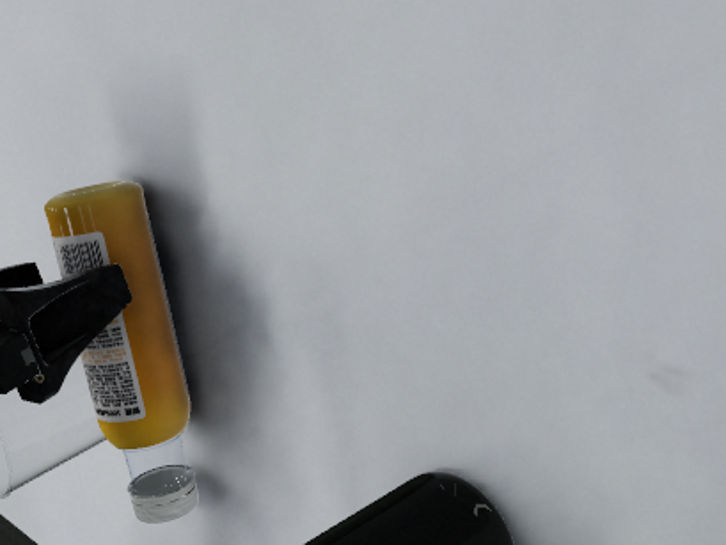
* **the orange juice bottle seen at <130, 375> depth:** 0.489 m
* **the spot at pixel <110, 352> observed depth:** 0.485 m
* **direct distance the spot at pixel <123, 215>–the orange juice bottle seen at <130, 375>:** 0.086 m
* **range to the spot at pixel <4, 370>:** 0.383 m
* **the spot at pixel <123, 215>/the spot at pixel <18, 355> closer to camera:** the spot at pixel <18, 355>
* **the spot at pixel <11, 276> observed depth:** 0.504 m
* **d(the spot at pixel <110, 352>, the spot at pixel <18, 355>):** 0.099 m
